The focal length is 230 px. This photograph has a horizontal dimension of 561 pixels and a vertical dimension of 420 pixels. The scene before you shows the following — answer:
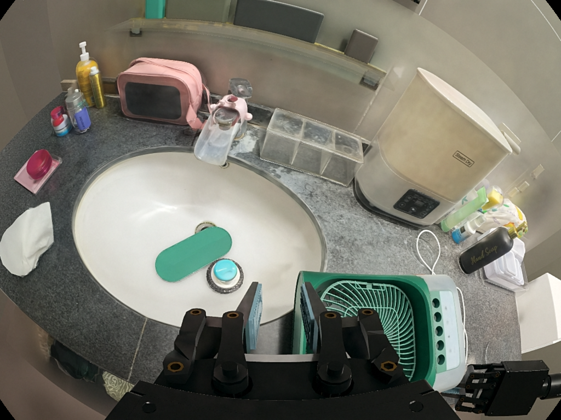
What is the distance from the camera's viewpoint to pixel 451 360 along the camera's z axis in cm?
21.7

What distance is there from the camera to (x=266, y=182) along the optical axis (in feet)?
1.743

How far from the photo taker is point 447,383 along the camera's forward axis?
204mm

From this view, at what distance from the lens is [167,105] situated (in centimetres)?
44.9

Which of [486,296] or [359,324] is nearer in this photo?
[359,324]

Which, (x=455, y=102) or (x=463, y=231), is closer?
(x=455, y=102)

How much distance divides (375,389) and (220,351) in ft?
0.192

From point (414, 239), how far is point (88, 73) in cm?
95.3

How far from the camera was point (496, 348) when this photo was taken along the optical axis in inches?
14.24

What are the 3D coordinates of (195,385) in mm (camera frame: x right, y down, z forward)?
(-29, 60, 60)

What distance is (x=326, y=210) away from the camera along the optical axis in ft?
1.545

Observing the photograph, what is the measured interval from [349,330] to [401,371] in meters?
0.044

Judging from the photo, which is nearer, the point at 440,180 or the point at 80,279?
the point at 80,279

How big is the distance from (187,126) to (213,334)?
1.662 feet

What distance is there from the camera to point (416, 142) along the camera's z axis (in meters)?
0.337

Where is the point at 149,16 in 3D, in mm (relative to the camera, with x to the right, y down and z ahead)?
(-295, -437, 335)

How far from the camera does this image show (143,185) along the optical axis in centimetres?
53.0
